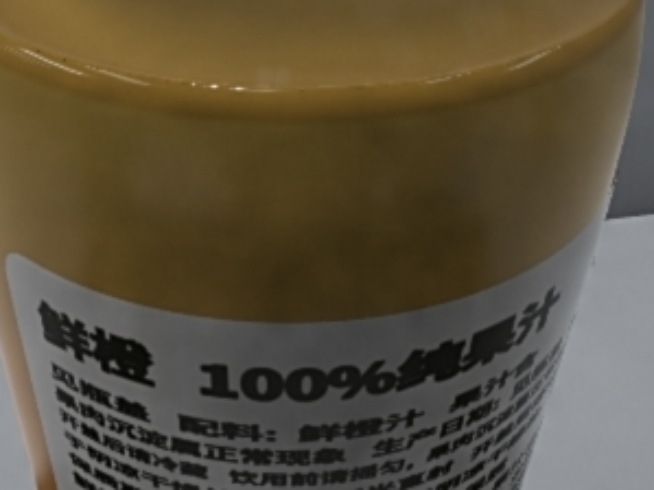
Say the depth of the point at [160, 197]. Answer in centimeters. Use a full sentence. The estimated depth of the point at [160, 197] from the camera is 4.8 centimeters.
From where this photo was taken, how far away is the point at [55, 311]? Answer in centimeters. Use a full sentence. The camera is separated from the point at [55, 311] by 5.6 centimeters.
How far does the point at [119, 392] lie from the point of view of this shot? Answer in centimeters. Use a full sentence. The point at [119, 392] lies at roughly 5.8 centimeters from the camera.
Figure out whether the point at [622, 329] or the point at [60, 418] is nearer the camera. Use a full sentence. Comparing how far the point at [60, 418] and the point at [622, 329] are from the camera, the nearer is the point at [60, 418].
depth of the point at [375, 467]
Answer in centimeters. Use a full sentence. From the look of it, the point at [375, 467] is 6.2 centimeters from the camera.
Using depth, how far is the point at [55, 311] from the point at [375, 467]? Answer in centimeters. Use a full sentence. The Euclidean distance from the point at [55, 311] to the point at [375, 467] measures 2.4 centimeters.
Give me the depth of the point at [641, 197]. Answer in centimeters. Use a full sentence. The camera sees the point at [641, 197] at a depth of 27.3 centimeters.
